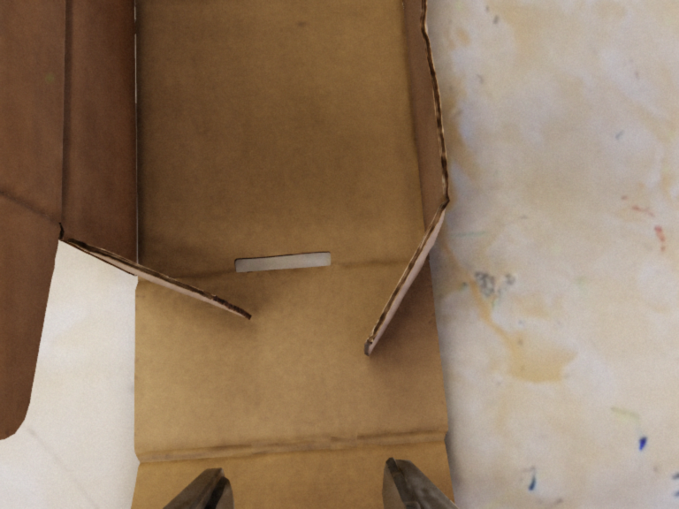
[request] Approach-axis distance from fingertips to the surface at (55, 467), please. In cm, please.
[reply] 4
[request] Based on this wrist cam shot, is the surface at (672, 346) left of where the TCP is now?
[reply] No
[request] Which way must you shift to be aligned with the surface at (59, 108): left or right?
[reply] left
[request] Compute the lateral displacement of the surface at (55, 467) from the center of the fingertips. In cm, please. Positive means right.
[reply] -7
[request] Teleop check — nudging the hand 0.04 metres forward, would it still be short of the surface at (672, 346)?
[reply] Yes
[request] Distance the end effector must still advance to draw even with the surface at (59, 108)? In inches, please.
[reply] 3
